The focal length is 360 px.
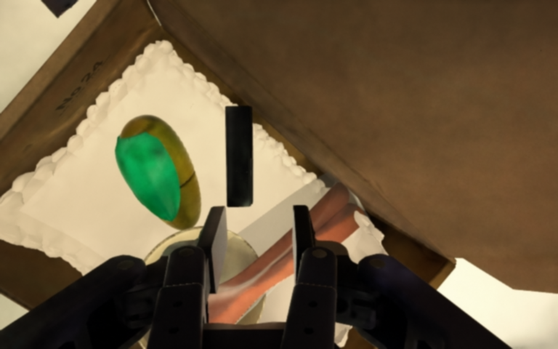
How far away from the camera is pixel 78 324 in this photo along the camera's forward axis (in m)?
0.098

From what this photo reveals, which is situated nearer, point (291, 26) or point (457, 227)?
point (291, 26)

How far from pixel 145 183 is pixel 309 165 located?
0.136 meters

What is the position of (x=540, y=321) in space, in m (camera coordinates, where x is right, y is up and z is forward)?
(0.264, -0.148, 0.364)

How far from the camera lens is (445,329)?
9.0 cm

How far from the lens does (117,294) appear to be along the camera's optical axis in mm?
108

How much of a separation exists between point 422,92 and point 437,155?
0.033 meters

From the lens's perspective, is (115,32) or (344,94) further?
(115,32)

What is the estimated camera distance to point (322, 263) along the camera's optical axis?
11.6 cm

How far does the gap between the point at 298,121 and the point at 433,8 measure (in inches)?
3.56

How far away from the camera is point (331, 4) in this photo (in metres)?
0.123

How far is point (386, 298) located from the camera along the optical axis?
0.381ft

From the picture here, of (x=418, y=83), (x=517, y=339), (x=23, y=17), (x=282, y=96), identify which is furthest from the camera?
(x=517, y=339)

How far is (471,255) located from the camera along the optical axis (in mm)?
199

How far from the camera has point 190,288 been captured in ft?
0.322

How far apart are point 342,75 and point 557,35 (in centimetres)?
7.0

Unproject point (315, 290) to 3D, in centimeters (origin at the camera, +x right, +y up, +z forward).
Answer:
(1.0, -3.1, 9.8)

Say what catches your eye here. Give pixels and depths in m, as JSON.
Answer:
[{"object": "small black bar", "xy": [240, 155], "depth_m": 0.241}]
